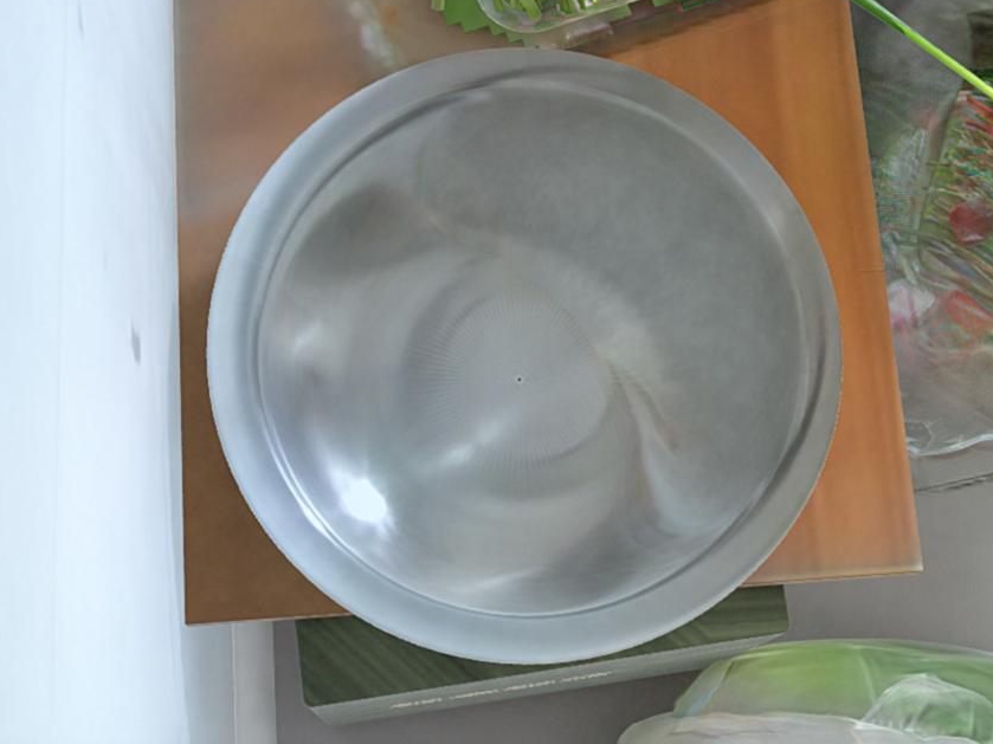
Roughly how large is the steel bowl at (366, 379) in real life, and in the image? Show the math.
Physical size ≈ 34.3 cm
Edges: (302, 133), (746, 578)
Size in pixels = √((746 − 302)² + (578 − 133)²) = 629 px
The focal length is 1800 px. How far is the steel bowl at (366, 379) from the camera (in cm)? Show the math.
Depth = focal length × physical size / size in pixels = 1800 × 34.3 / 629 = 98.2 cm
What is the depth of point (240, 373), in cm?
96.0
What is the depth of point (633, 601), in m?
0.944
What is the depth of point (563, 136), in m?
1.063
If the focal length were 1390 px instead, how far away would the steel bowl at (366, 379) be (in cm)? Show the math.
Depth = focal length × physical size / size in pixels = 1390 × 34.3 / 629 = 75.8 cm
